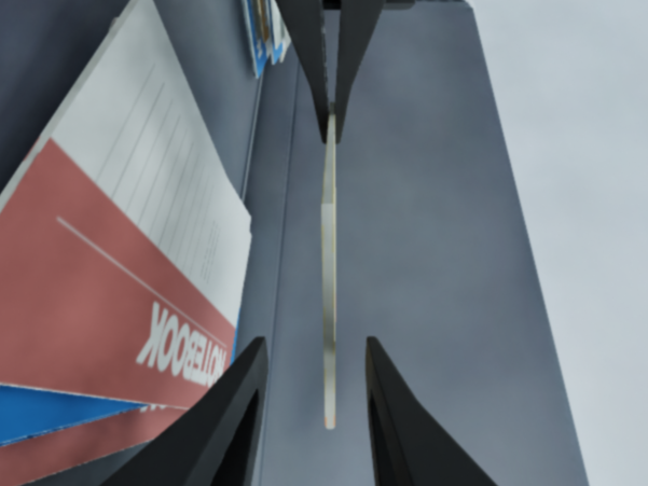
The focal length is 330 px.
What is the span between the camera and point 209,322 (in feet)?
0.85

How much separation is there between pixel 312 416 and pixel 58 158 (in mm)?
311

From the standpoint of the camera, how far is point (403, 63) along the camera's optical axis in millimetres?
512

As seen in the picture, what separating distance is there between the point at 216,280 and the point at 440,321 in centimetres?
24.2

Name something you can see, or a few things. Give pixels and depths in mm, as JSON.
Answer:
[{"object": "thin beige notebook", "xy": [327, 238], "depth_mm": 92}, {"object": "red striped white notebook", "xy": [138, 233], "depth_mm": 162}]

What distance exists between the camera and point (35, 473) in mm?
129

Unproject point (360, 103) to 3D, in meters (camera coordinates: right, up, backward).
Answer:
(0.058, 0.209, -0.484)

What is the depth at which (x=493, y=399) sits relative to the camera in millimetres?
340

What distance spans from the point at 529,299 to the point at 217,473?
385 mm

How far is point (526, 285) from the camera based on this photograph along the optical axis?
379 mm

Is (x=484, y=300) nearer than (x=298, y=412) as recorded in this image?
No

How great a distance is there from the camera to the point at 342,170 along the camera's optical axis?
0.44m

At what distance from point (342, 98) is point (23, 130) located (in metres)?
0.13

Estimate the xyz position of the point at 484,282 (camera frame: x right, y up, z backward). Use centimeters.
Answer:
(18.7, -4.5, -38.2)

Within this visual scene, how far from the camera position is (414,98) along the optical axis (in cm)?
48.5

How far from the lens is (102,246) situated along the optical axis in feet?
0.45

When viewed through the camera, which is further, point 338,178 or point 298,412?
point 338,178

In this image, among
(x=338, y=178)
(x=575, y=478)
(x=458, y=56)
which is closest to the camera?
(x=575, y=478)
